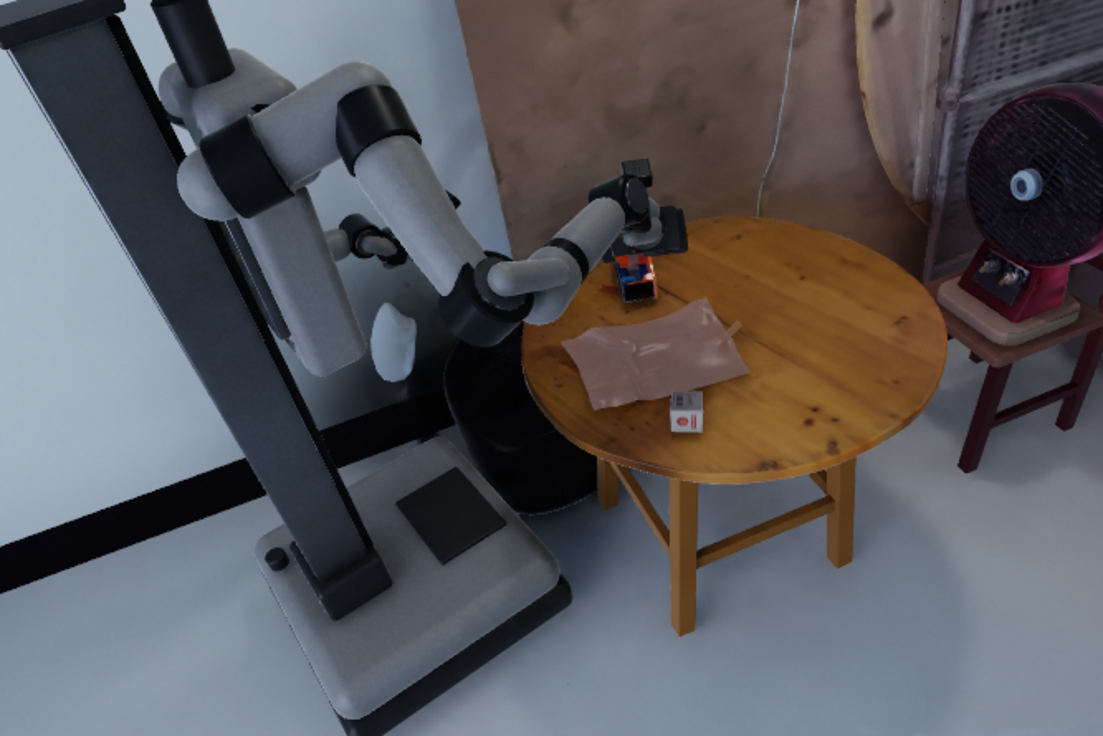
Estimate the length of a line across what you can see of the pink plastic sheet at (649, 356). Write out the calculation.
Physical size ≈ 24.5 cm
Edge pixels: (580, 375), (729, 335)
Size in pixels = √((729 − 580)² + (375 − 335)²) = 154 px
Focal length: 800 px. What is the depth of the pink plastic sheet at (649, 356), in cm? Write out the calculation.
Distance = focal length × physical size / size in pixels = 800 × 24.5 / 154 = 127.3 cm
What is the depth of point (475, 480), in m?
1.659
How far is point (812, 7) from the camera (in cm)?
161.8
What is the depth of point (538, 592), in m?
1.489
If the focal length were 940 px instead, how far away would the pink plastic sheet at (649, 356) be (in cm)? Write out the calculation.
Distance = focal length × physical size / size in pixels = 940 × 24.5 / 154 = 149.5 cm
